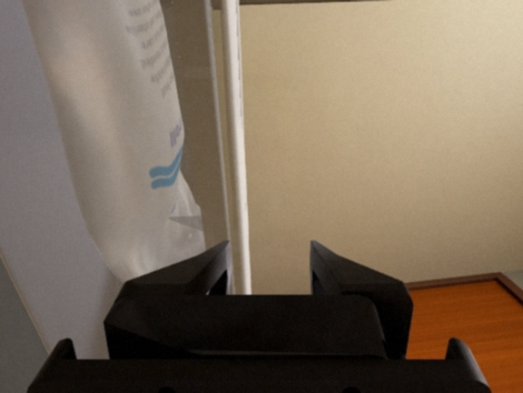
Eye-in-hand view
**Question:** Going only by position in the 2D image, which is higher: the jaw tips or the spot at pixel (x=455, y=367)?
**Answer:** The jaw tips.

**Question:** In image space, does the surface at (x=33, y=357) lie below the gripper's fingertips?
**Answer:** Yes.

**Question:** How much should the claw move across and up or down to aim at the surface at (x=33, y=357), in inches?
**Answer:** 5.6 in to the left; 3.6 in down.

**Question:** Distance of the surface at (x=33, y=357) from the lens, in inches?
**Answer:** 10.5 in.

